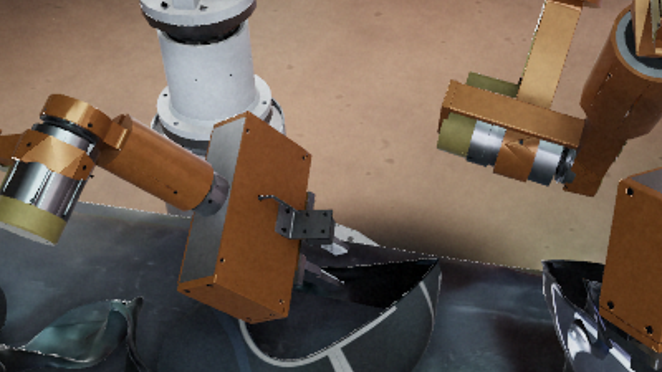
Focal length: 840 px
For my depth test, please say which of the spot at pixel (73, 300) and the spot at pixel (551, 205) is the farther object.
spot at pixel (551, 205)
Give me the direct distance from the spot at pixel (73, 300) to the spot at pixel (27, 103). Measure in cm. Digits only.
163
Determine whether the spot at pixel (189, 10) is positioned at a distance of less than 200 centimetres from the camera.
Yep
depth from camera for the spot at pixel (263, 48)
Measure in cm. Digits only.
254
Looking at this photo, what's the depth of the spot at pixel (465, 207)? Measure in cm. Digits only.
201
